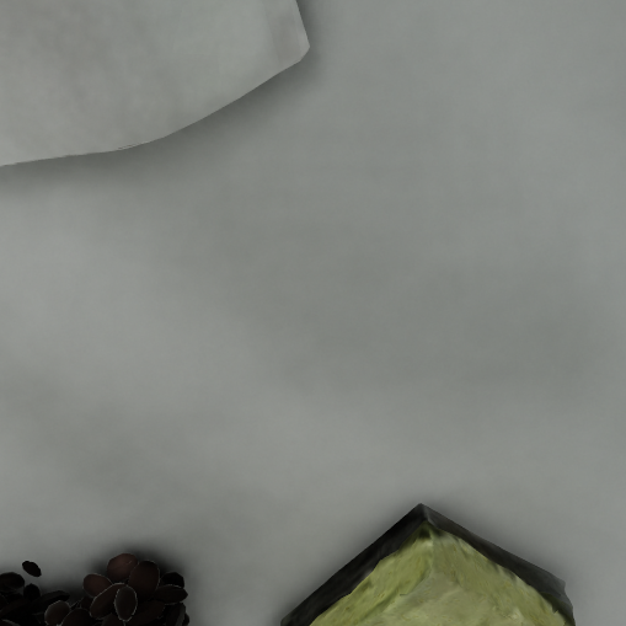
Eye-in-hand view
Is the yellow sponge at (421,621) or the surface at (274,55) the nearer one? surface at (274,55)
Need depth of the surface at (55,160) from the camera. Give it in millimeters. 198
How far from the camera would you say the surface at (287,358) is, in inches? 9.0
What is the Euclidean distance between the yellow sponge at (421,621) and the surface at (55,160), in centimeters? 13.8
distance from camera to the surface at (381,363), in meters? 0.231
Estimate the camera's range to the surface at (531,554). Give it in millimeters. 270
